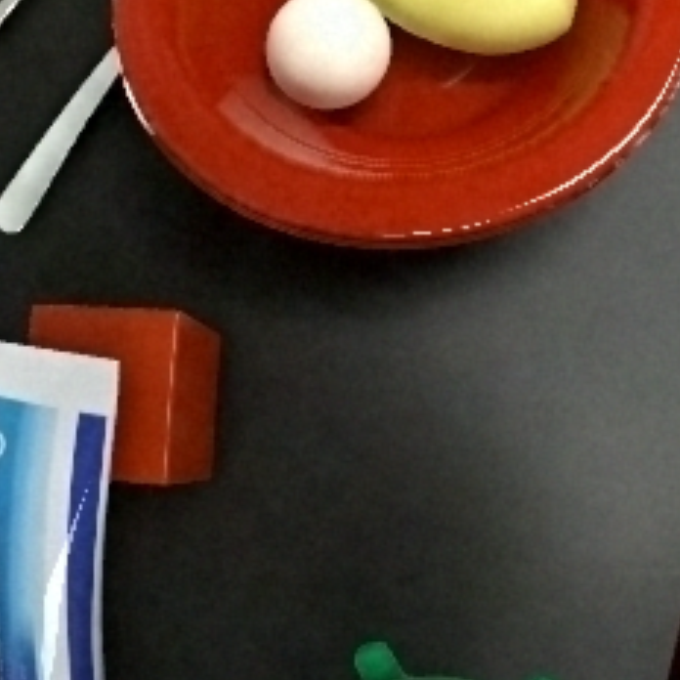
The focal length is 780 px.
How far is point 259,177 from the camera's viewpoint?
0.671ft

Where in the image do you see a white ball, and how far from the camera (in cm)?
(326,48), 21.7 cm

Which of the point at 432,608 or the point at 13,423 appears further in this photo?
the point at 432,608

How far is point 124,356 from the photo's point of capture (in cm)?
21.1

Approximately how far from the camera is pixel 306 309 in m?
0.256

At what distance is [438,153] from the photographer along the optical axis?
0.730 feet

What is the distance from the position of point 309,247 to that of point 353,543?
0.321 feet

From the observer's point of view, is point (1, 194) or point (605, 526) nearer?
point (605, 526)

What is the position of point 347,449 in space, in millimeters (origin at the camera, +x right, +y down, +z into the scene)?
(2, 35, 249)

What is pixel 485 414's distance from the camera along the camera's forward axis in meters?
0.246

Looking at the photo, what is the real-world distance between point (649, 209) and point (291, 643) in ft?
0.619

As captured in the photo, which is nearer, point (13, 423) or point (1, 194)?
point (13, 423)

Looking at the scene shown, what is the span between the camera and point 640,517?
0.236m

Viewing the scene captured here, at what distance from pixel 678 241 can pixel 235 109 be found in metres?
0.152

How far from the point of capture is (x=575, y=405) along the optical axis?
24.3 cm

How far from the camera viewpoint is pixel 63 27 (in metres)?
0.280

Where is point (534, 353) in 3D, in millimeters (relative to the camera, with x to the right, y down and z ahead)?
(63, 4, 246)

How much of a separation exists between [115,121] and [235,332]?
0.303 feet
